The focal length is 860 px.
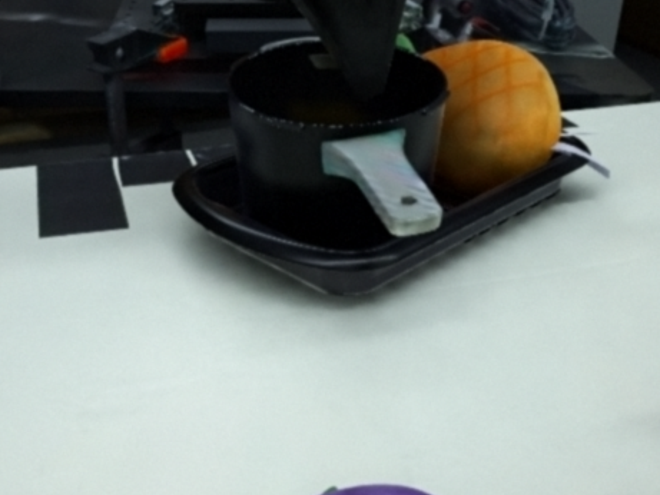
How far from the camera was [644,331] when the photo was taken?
0.41 meters

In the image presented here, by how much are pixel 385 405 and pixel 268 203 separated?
0.439 ft

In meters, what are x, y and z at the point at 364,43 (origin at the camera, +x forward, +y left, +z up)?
(0.405, -0.016, 0.094)

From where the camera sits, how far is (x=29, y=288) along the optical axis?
42.9cm

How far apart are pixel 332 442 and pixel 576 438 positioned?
9.7 cm

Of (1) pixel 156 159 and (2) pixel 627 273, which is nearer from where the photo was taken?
(2) pixel 627 273

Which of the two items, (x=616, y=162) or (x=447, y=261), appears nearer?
(x=447, y=261)

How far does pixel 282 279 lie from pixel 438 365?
0.338 feet

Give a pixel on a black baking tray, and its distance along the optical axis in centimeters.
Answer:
(476,215), 44.8 centimeters

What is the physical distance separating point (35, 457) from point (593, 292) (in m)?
0.28

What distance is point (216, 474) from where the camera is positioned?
1.029ft

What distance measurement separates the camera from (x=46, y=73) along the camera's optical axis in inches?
28.08

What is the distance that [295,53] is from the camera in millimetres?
492

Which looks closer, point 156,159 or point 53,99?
point 156,159

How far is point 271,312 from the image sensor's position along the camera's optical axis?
1.357 feet

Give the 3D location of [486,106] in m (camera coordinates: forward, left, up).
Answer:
(0.481, -0.086, 0.077)

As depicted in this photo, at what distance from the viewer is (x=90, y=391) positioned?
0.36 m

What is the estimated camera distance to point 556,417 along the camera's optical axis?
0.35 metres
